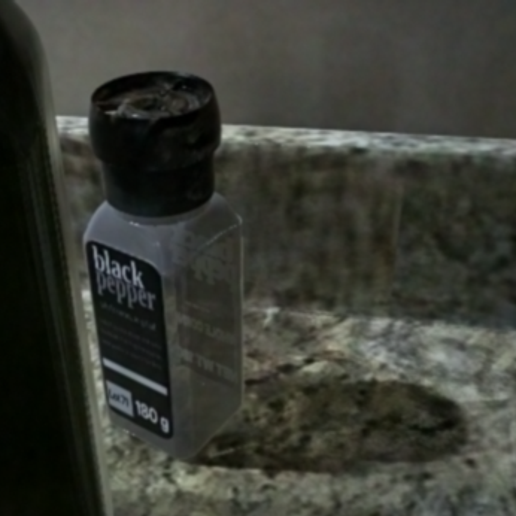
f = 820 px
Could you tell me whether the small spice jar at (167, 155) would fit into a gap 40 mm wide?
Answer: No
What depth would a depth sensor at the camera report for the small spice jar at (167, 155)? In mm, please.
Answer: 306 mm from the camera.
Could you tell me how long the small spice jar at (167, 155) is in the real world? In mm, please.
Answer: 173 mm or so.
